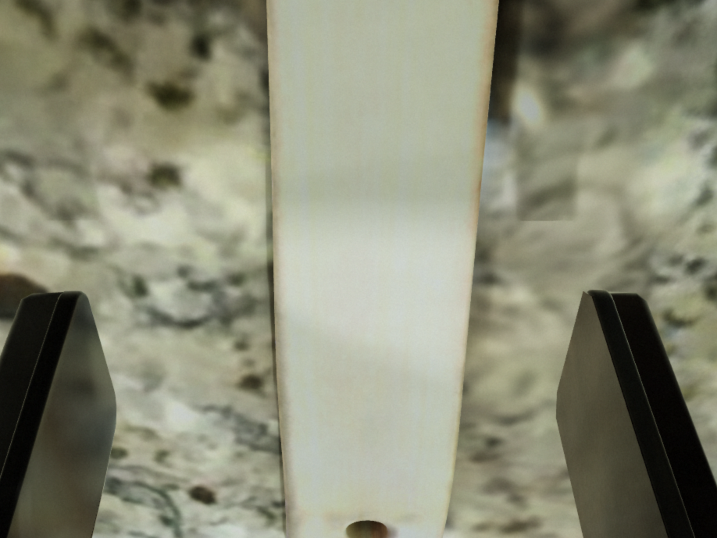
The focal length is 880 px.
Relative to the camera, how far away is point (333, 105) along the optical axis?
0.309 feet

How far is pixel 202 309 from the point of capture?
125 mm

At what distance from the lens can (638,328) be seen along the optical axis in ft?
0.295

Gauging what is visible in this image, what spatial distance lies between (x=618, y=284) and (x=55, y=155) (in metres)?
0.077

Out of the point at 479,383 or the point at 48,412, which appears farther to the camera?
the point at 479,383

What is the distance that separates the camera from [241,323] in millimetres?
127

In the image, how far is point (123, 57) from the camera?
99mm

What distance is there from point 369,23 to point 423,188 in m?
0.021

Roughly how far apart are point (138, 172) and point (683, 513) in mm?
73

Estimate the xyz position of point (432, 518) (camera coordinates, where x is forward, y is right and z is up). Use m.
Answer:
(0.147, 0.012, -0.042)

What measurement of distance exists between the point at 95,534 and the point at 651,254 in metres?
0.111

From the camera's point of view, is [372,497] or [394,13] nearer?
[394,13]

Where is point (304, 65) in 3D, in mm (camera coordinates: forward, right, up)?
(91, -6, 21)

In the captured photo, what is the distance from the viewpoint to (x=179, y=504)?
0.515 ft

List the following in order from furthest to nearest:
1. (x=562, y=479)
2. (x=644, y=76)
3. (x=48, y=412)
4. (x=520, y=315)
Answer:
(x=562, y=479) > (x=520, y=315) > (x=644, y=76) > (x=48, y=412)

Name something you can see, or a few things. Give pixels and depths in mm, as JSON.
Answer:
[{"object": "slotted wooden spatula", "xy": [377, 344], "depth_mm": 119}]

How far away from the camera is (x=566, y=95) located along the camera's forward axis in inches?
4.08

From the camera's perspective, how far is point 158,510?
15.8cm
